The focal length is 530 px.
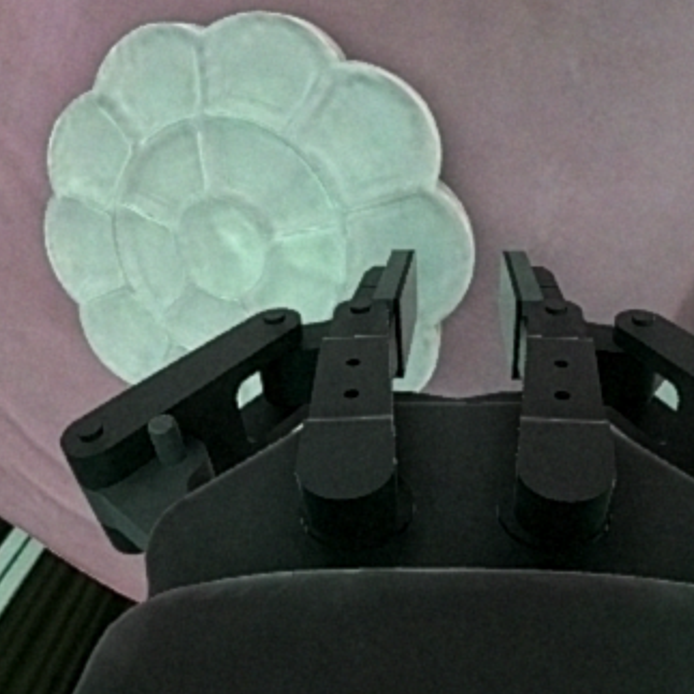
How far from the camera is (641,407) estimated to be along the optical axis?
0.103 m

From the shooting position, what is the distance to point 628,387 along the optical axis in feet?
0.333

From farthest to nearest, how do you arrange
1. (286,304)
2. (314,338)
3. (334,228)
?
(286,304) → (334,228) → (314,338)

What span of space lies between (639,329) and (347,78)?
0.114m

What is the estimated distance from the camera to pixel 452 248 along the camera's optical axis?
172 millimetres

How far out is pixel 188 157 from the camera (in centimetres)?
17.8

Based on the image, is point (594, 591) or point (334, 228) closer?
point (594, 591)

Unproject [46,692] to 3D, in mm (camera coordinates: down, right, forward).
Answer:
(442, -395, 506)

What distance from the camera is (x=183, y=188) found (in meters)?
0.184

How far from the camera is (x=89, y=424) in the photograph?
83mm

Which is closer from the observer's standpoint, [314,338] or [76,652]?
[314,338]

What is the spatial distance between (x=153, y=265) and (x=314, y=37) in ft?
0.358

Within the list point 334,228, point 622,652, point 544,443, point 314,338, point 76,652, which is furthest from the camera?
point 76,652

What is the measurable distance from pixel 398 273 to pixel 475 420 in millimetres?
62

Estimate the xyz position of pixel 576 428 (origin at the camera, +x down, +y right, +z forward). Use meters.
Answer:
(0.011, 0.029, 0.063)

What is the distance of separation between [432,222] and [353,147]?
0.037m

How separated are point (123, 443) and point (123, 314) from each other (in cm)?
15.6

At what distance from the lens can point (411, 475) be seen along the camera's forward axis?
7.2cm

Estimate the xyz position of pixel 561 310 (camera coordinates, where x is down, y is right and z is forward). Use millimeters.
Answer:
(-7, 45, 105)

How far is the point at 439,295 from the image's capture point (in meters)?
0.182

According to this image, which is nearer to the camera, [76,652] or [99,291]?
[99,291]

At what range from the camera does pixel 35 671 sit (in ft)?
1.703

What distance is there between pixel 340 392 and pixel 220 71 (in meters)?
0.133
